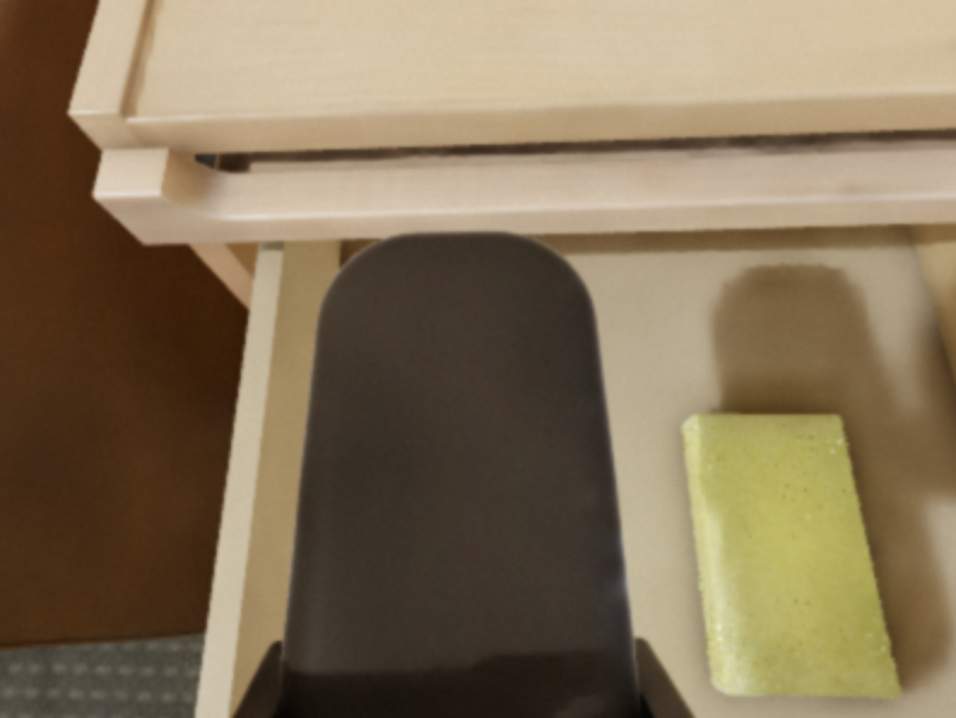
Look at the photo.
The real width of the yellow-green sponge is roughly seven centimetres.
The range from the camera to the yellow-green sponge is thirty centimetres.
